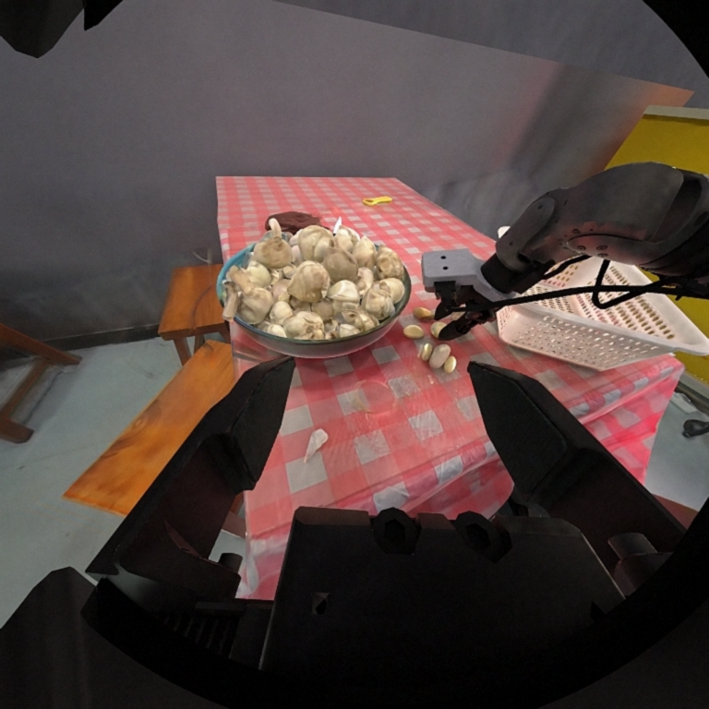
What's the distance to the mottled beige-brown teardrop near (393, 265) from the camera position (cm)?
31.1

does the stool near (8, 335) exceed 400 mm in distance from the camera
Yes.

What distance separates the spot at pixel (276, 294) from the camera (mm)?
309

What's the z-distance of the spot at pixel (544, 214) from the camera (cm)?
20.1

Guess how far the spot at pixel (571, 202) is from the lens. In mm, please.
181

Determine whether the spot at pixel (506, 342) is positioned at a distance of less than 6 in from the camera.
No.

